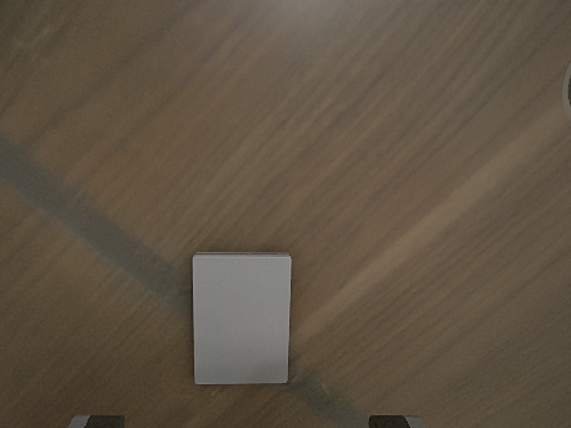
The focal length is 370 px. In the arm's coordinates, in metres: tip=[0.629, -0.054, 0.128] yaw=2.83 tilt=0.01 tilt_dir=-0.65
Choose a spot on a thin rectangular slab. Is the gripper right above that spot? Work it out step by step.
Thin rectangular slab: at (256, 338)
Going straight down, the gripper lands at: (246, 294)
Gap right in the image ~ 0.006 m
Gap up in the image ~ -0.028 m
Image right, in the arm's axes = (cos(yaw), sin(yaw)) = (cos(2.83), sin(2.83)) = (-0.952, 0.307)
Image up, in the arm's axes = (-sin(yaw), cos(yaw)) = (-0.307, -0.952)
Move = gap right * image right + gap up * image up = 0.006 * (-0.952, 0.307) + (-0.028) * (-0.307, -0.952) = (0.003, 0.028) m
New position = tip + move = (0.629, -0.054) + (0.003, 0.028) = (0.632, -0.026) m
Distance to move = sqrt(0.003**2 + 0.028**2) = 0.028 m
Lined up (within 0.02 m)? 0.028 >= 0.02, so no
